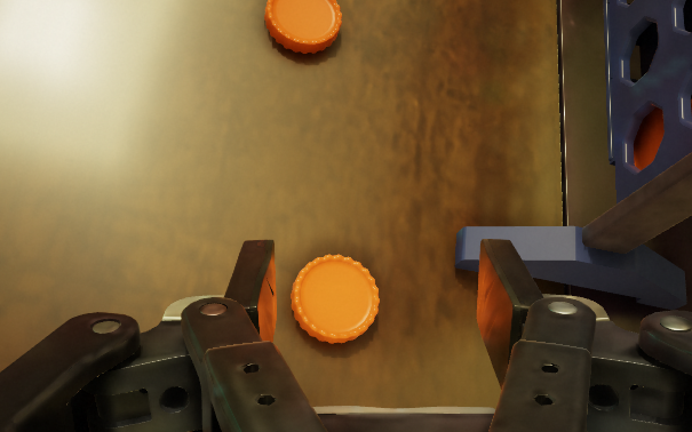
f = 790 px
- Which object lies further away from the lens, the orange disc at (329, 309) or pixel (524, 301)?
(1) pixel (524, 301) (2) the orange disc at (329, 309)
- 2
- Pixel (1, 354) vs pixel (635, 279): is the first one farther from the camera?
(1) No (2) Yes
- 1
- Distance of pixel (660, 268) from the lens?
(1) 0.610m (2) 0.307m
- 2
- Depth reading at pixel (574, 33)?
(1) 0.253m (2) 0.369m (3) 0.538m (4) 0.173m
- 2
